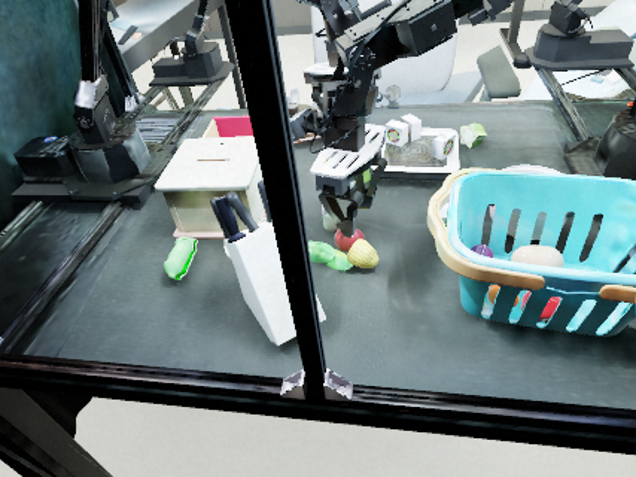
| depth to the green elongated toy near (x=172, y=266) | 25 inches |
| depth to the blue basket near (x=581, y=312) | 21 inches |
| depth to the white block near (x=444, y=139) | 30 inches |
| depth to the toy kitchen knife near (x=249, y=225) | 20 inches |
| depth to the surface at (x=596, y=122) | 35 inches |
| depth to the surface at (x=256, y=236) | 20 inches |
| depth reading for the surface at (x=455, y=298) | 23 inches |
